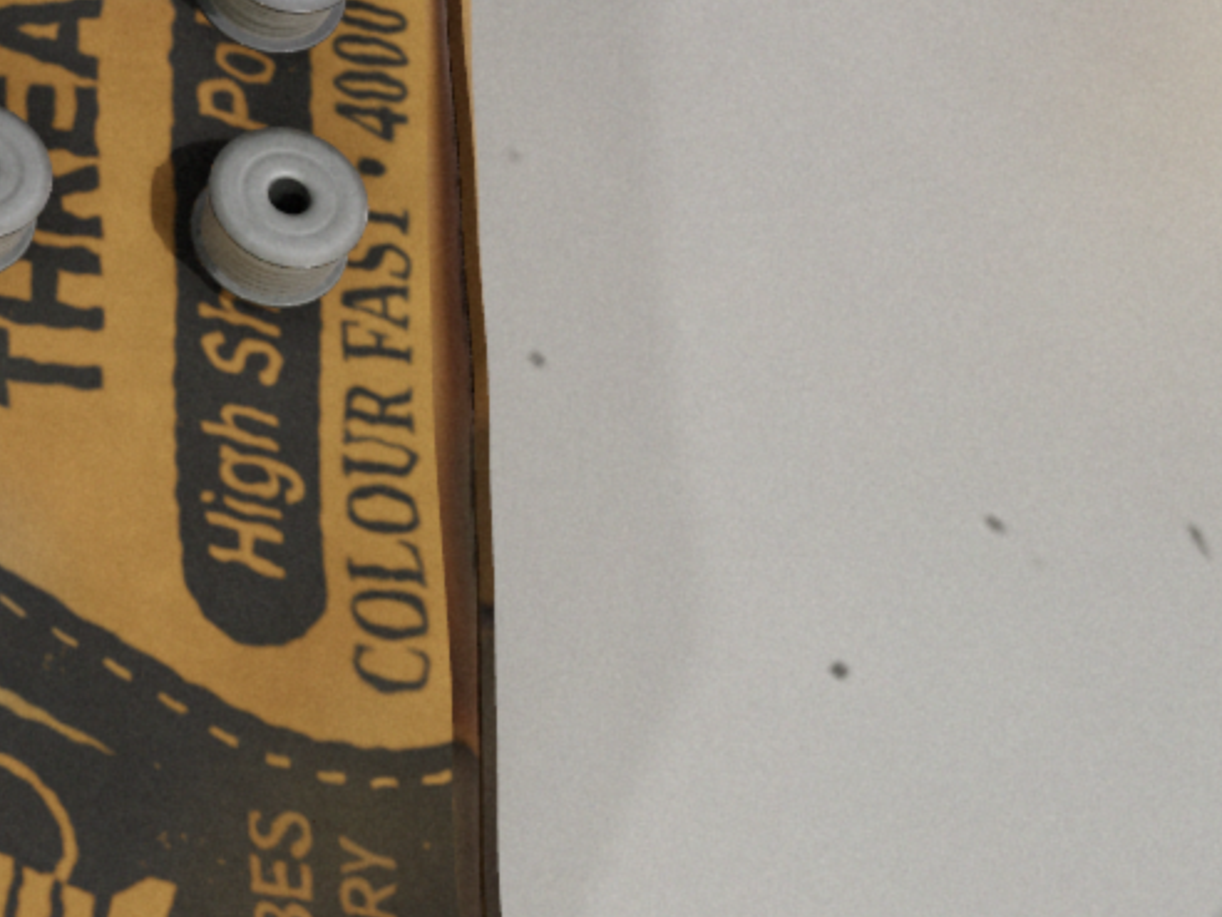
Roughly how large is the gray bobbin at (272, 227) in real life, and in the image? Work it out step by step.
Physical size ≈ 2.4 cm
Edge pixels: (238, 297), (318, 137)
Size in pixels = √((318 − 238)² + (297 − 137)²) = 179 px
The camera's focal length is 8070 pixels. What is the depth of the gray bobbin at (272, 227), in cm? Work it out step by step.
Depth = focal length × physical size ÷ size in pixels = 8070 × 2.4 ÷ 179 = 108.2 cm
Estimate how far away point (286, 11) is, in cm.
108.5
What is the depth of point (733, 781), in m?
1.170
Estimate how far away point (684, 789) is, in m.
1.167
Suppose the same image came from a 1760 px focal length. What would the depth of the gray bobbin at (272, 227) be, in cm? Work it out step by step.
Depth = focal length × physical size ÷ size in pixels = 1760 × 2.4 ÷ 179 = 23.6 cm
